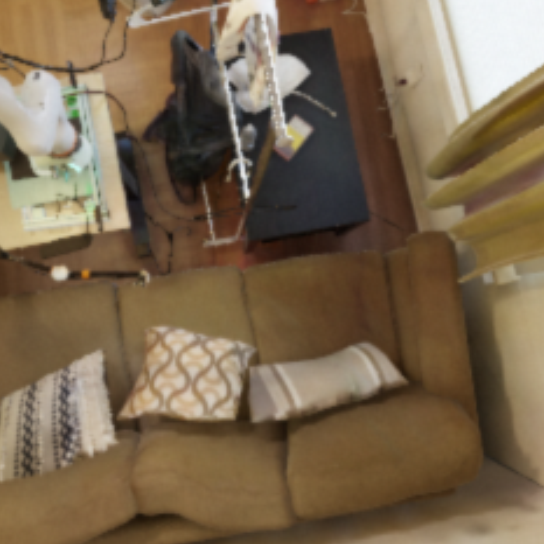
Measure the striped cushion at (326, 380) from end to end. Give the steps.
Actual span: about 59.3 cm
Endpoints: (248, 398), (394, 365)
Span in pixels = sqrt((394 - 248)^2 + (398 - 365)^2) = 150 px
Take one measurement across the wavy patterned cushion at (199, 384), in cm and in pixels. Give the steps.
Actual span: about 39.0 cm
Endpoints: (142, 372), (240, 394)
Span in pixels = sqrt((240 - 142)^2 + (394 - 372)^2) = 100 px
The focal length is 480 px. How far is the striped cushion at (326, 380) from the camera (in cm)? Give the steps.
Distance = focal length * actual span / span in pixels = 480 * 59.3 / 150 = 189.8 cm
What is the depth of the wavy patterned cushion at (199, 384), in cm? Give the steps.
Distance = focal length * actual span / span in pixels = 480 * 39.0 / 100 = 187.2 cm
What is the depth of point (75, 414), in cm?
178.5
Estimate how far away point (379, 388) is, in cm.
185.2
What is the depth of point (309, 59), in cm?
217.5
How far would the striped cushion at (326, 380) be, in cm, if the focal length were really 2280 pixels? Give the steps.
Distance = focal length * actual span / span in pixels = 2280 * 59.3 / 150 = 901.4 cm
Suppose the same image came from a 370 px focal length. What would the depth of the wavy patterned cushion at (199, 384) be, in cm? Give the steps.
Distance = focal length * actual span / span in pixels = 370 * 39.0 / 100 = 144.3 cm
